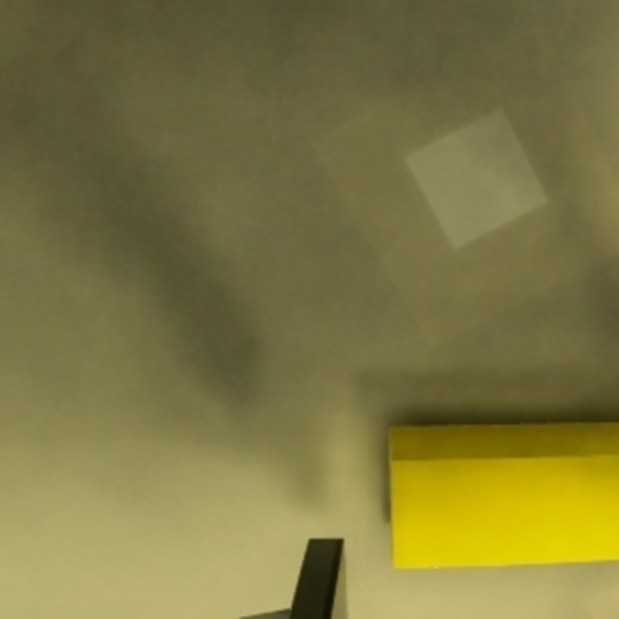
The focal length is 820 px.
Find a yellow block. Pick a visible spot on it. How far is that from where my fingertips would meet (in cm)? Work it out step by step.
Where the fingertips would meet: at (533, 557), depth ≈ 17.2 cm
Yellow block: at (457, 484), depth ≈ 17.1 cm
Ahead = object depth − fingertip depth = 17.1 − 17.2 = -0.1 cm
Right of the fingertips ≈ -1.6 cm
Down from the fingertips ≈ -1.6 cm
Straight-line distance = √(ahead² + right² + down²) = √((-0.1)² + (-1.6)² + (-1.6)²) = 2.3 cm
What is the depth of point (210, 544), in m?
0.194
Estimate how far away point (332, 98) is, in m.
0.148
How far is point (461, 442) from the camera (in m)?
0.174
